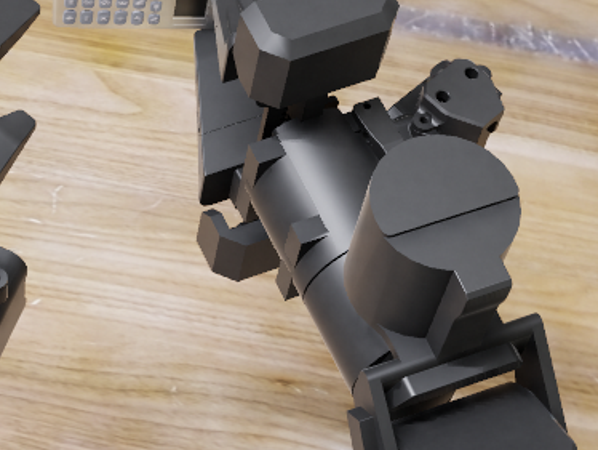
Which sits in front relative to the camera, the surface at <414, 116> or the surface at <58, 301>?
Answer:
The surface at <414, 116>.
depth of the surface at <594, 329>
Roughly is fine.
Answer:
Approx. 46 inches.
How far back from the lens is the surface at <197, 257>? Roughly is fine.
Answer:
Approx. 46 inches.
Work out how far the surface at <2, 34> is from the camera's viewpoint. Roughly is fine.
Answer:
Approx. 32 inches.
